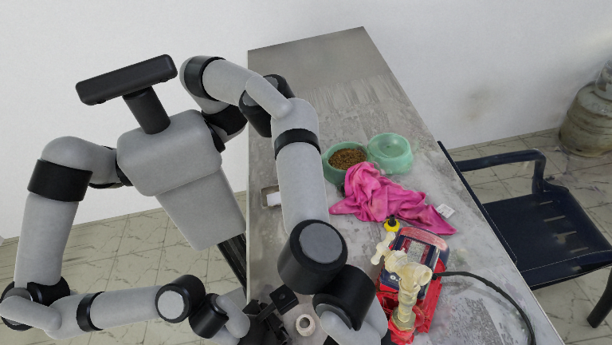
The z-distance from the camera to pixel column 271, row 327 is 630 millimetres.
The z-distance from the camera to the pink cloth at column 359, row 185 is 935 millimetres.
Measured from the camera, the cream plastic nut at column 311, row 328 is 695 millimetres away.
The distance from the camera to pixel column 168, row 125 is 725 millimetres.
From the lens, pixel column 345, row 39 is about 1631 millimetres away.
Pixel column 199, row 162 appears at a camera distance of 746 millimetres.
